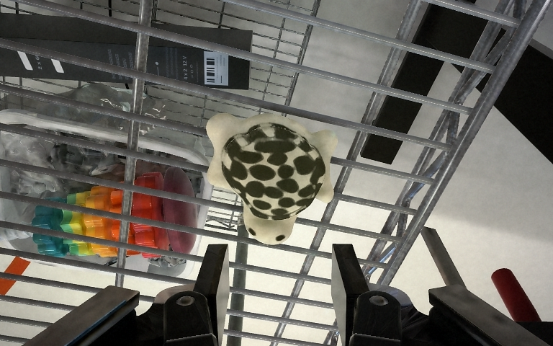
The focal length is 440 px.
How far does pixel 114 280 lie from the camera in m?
1.27

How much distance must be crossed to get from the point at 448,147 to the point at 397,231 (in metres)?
0.06

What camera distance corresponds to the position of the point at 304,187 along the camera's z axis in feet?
0.62

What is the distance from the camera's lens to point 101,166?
2.403 ft

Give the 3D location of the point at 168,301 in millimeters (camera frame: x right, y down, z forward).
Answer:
(-29, 35, 121)

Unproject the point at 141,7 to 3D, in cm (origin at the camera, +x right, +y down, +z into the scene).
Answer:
(-5.3, -6.5, 17.6)

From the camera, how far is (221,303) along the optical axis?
5.62 inches

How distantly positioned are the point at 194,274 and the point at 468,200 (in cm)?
76.1

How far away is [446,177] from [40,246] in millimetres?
691

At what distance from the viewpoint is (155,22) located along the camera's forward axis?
0.78m

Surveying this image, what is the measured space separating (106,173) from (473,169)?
2.701ft

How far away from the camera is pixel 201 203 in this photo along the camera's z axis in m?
0.23

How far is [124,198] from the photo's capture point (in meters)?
0.23

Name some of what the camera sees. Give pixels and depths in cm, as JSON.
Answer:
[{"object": "white toy", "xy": [260, 166], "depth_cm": 18.3}]

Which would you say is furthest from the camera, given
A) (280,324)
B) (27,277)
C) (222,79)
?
(222,79)

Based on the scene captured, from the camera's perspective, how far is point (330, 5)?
33.76 inches

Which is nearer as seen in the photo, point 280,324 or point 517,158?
point 280,324

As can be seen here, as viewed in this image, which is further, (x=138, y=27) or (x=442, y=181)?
(x=442, y=181)
